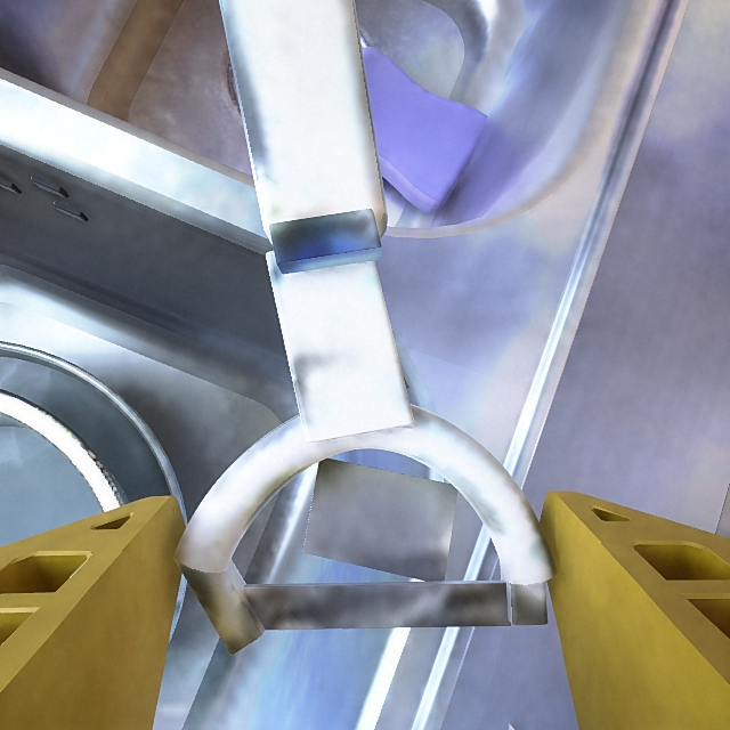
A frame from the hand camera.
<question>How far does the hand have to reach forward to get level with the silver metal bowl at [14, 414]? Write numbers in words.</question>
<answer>Ten centimetres.</answer>
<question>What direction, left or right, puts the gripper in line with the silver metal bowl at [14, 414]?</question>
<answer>Left.</answer>
